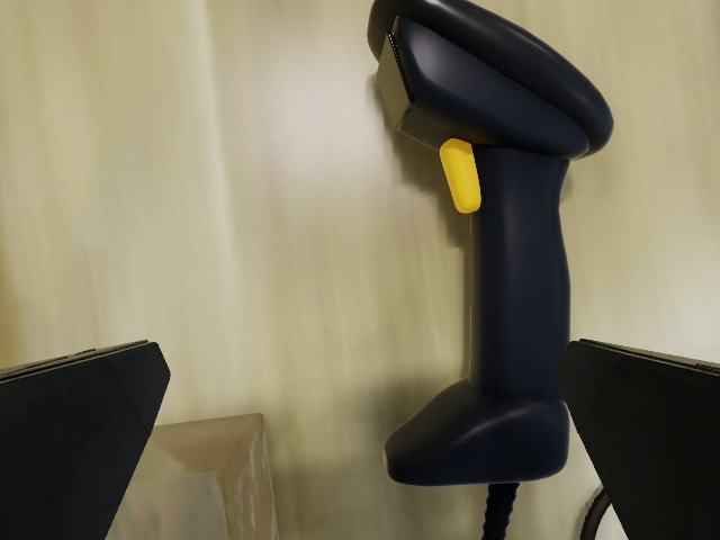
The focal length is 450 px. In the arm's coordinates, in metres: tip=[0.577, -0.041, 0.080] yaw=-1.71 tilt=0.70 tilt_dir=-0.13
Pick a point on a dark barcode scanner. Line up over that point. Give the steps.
Dark barcode scanner: pixel (529, 105)
Spot straight below the gripper: (362, 300)
Gap right in the image ≈ 0.053 m
Gap up in the image ≈ 0.066 m
Image right, in the arm's axes = (cos(yaw), sin(yaw)) = (cos(-1.71), sin(-1.71)) = (-0.139, -0.990)
Image up, in the arm's axes = (-sin(yaw), cos(yaw)) = (0.990, -0.139)
Move = gap right × image right + gap up × image up = 0.053 × (-0.139, -0.990) + 0.066 × (0.990, -0.139) = (0.058, -0.062) m
New position = tip + move = (0.577, -0.041) + (0.058, -0.062) = (0.635, -0.103) m
Distance to move = √(0.058² + (-0.062)²) = 0.085 m
Lined up to begin with (within 0.02 m)? 0.085 ≥ 0.02, so no
